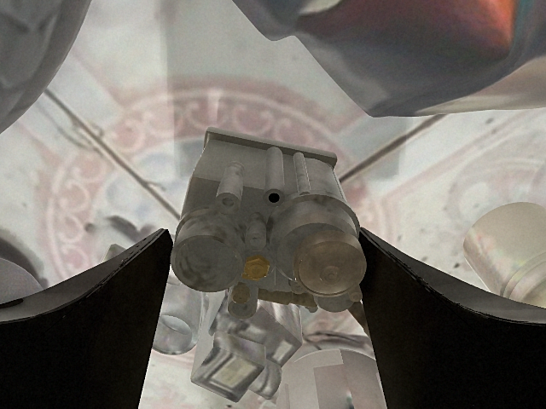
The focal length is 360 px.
Between the grey carburetor at (230, 205) and the spot at pixel (8, 343), the nearer to the camera turns out to be the spot at pixel (8, 343).
Between the spot at pixel (210, 270) and the spot at pixel (92, 405), the nearer to the camera turns out to be the spot at pixel (92, 405).
Between the spot at pixel (29, 320) and the spot at pixel (36, 75), the nearer to the camera turns out to be the spot at pixel (29, 320).
